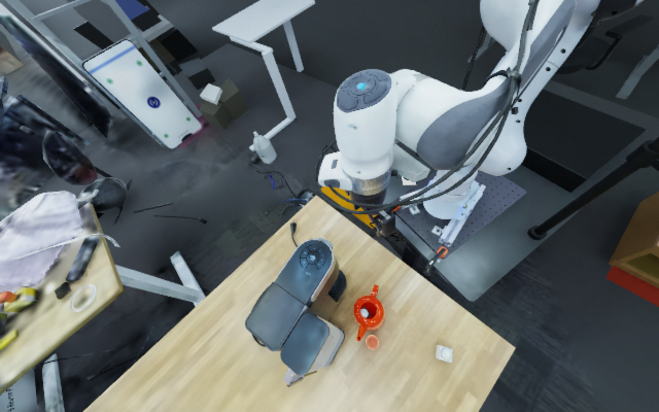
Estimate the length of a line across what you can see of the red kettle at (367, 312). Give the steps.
Real span ≈ 10.1 cm
Opposite edges: (354, 314), (384, 310)
Span in the image = √((384 - 354)² + (314 - 310)²) = 30 px
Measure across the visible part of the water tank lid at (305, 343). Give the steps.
Real span ≈ 7.9 cm
Opposite edges: (290, 335), (319, 352)
Span in the image = √((319 - 290)² + (352 - 335)²) = 34 px
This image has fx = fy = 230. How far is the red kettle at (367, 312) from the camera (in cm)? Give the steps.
Distance = focal length · real span / span in the image = 230 · 10.1 / 30 = 77.4 cm
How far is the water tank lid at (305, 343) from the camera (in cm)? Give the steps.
Distance = focal length · real span / span in the image = 230 · 7.9 / 34 = 53.4 cm
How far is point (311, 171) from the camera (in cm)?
221.4
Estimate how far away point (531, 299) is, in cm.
136.4
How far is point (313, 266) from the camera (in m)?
0.631
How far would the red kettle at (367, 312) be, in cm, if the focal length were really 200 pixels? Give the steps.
Distance = focal length · real span / span in the image = 200 · 10.1 / 30 = 67.3 cm
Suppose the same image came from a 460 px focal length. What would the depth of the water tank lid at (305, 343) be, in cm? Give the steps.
Distance = focal length · real span / span in the image = 460 · 7.9 / 34 = 106.9 cm
